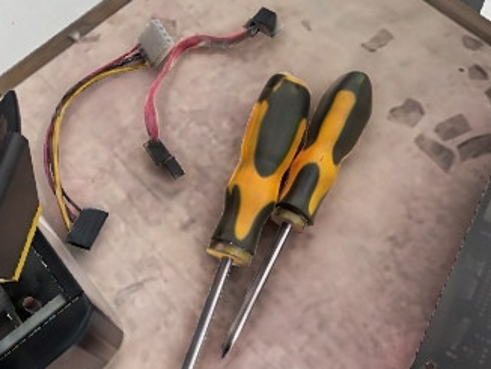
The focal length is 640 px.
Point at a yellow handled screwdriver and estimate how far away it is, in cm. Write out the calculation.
Pixel: (339, 115)
Opposite edges: (221, 356), (363, 72)
Span in the image = sqrt((363 - 221)^2 + (356 - 72)^2) = 318 px
Physical span: about 16.9 cm
Depth = focal length * physical span / span in the image = 640 * 16.9 / 318 = 34.0 cm
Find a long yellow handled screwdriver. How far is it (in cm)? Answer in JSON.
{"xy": [234, 244], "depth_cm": 32.2}
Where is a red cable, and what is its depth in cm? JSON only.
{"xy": [157, 154], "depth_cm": 36.2}
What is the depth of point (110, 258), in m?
0.354
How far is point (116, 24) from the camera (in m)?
0.431
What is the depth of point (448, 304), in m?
0.282
